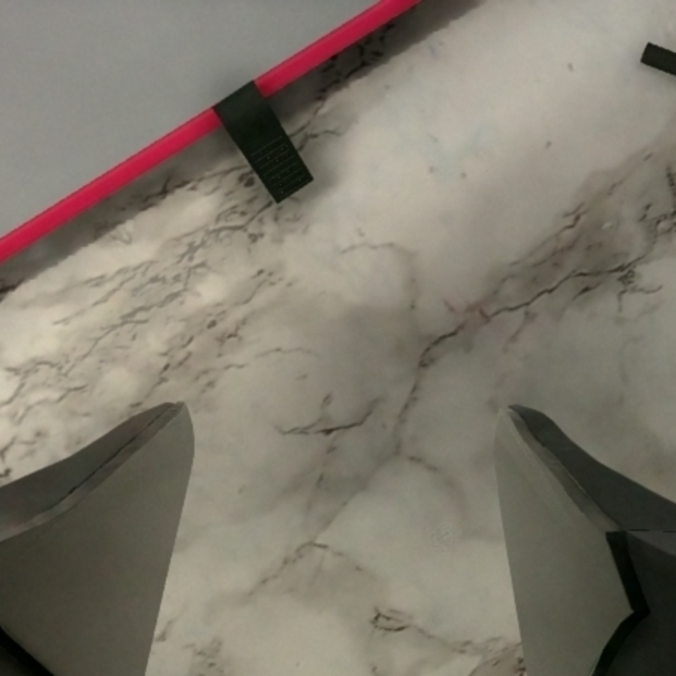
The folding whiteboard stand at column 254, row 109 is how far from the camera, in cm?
approximately 17.3 cm
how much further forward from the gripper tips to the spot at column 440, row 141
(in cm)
approximately 10.4 cm
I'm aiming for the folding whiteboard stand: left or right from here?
left
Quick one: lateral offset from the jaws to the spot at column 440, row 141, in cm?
2.4 cm to the right
